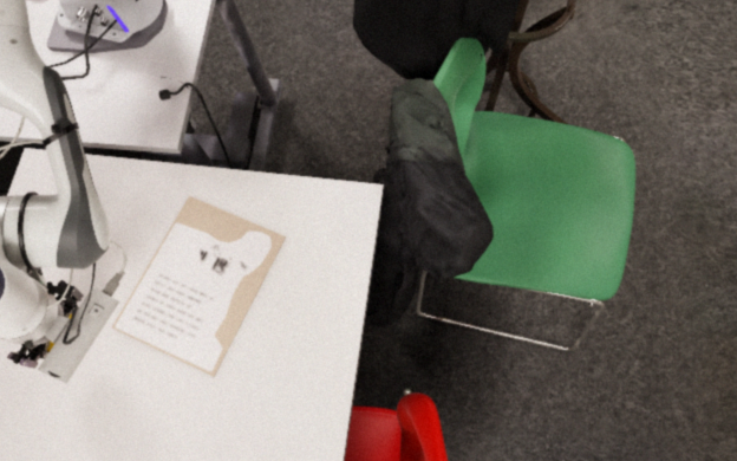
the green chair near <569, 212>/the cardboard sheet near <223, 266> farther from lens ... green chair
the green chair near <569, 212>–the cardboard sheet near <223, 266> distance (metres) ... 0.83
the dark grey garment near <419, 108> vs the spot at <651, 212> nearer ... dark grey garment near <419, 108>
real distance the spot at <100, 344> to the dark grey garment near <419, 108> (metres) ... 0.75
